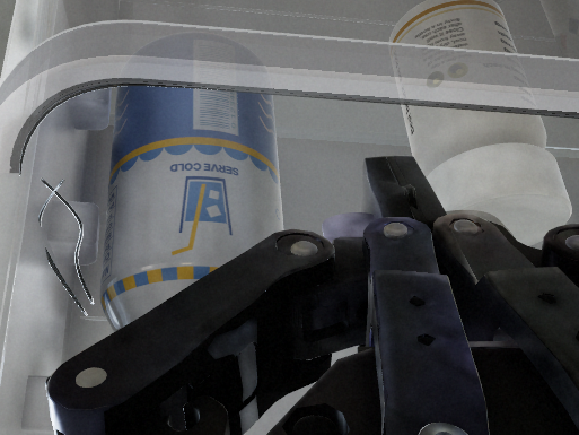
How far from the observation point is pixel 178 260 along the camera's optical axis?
0.198 metres

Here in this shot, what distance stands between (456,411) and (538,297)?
1.15 inches

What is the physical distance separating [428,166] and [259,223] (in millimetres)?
64

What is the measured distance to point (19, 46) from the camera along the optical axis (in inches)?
8.12

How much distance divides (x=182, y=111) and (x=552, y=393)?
0.164 metres

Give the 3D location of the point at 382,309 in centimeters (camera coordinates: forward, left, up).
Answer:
(9.6, -1.3, -1.3)

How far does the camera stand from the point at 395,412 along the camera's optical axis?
7.8cm

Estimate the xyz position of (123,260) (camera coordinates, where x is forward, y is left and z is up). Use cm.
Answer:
(20.5, 5.4, -1.4)

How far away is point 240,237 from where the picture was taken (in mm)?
208

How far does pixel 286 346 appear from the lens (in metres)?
0.123

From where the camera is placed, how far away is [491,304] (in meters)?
0.105

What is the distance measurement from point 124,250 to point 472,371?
14.3 cm

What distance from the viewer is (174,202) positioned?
0.682 feet

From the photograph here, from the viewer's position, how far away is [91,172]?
28.3cm

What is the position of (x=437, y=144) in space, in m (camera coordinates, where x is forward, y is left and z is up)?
(0.228, -0.049, 0.025)

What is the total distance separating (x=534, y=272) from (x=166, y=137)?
145 millimetres

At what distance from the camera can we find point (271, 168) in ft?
0.777
